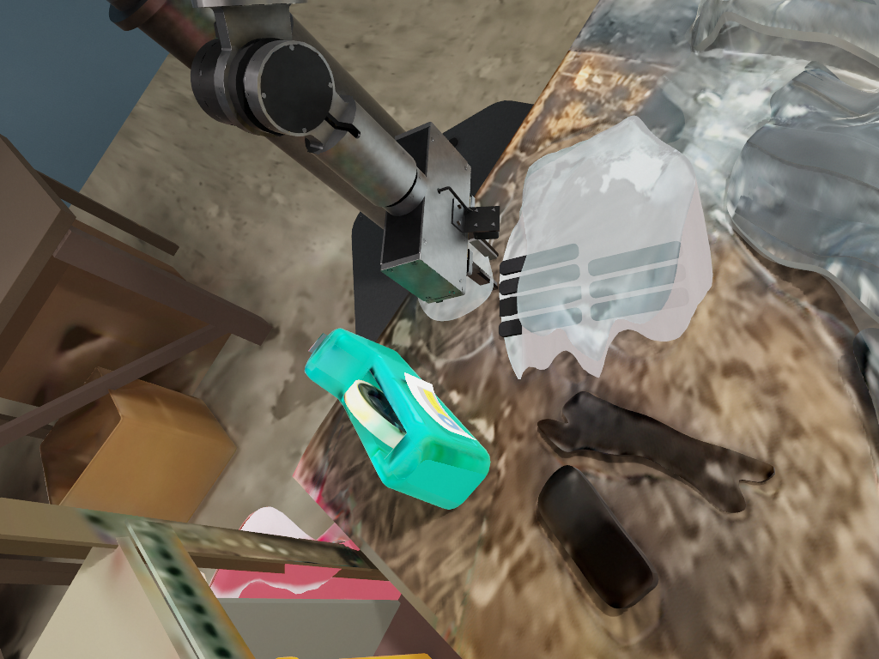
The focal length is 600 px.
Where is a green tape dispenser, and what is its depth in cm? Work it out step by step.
Pixel: (404, 407)
Endpoints: (326, 334), (463, 501)
Apparent size = √((463 - 326)² + (501 - 334)²) = 216 px
Actual size ≈ 21.1 cm
Distance from the camera = focal length · actual size / apparent size = 600 · 21.1 / 216 = 58.6 cm
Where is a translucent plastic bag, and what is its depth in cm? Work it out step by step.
Pixel: (577, 225)
Endpoints: (524, 263), (706, 230)
Apparent size = √((706 - 524)² + (263 - 230)²) = 185 px
Actual size ≈ 17.1 cm
Distance from the camera = focal length · actual size / apparent size = 600 · 17.1 / 185 = 55.5 cm
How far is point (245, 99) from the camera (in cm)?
42.7
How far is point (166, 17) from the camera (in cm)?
72.0
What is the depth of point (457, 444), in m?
0.533
